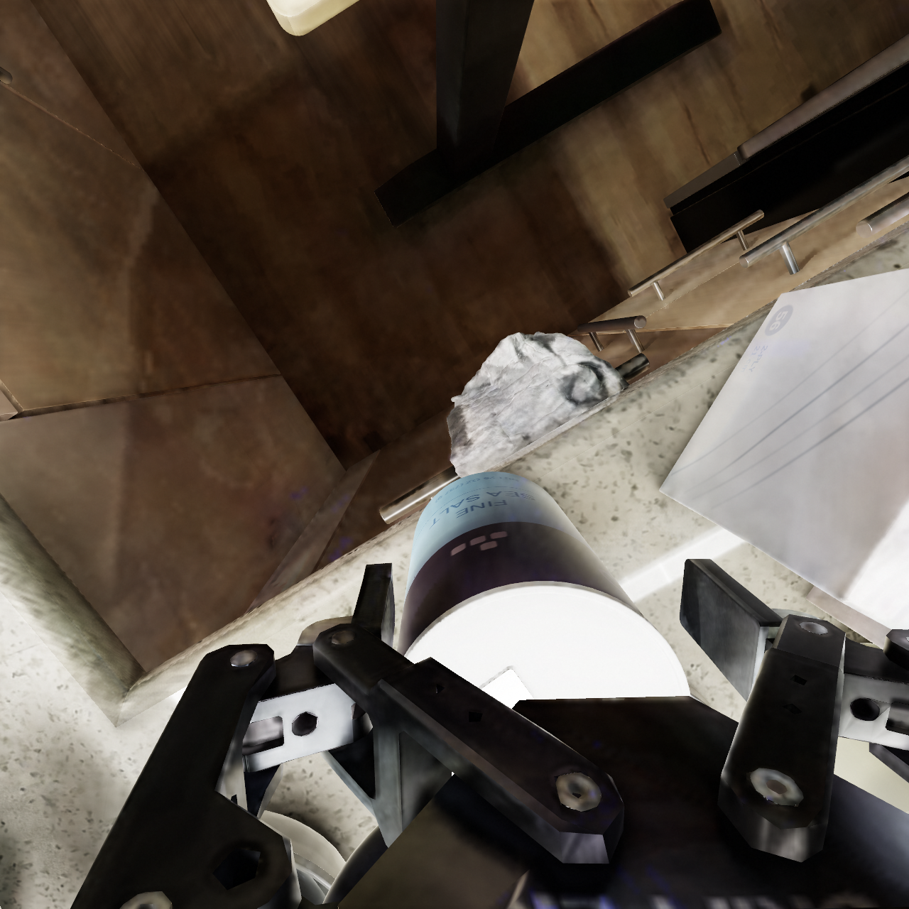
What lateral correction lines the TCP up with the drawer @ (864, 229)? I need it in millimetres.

Right by 246mm

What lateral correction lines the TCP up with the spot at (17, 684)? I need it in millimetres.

Left by 258mm

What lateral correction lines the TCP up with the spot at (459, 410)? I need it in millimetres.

Left by 12mm

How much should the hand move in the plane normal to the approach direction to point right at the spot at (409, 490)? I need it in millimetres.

Left by 57mm / down by 82mm

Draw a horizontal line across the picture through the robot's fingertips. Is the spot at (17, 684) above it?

No

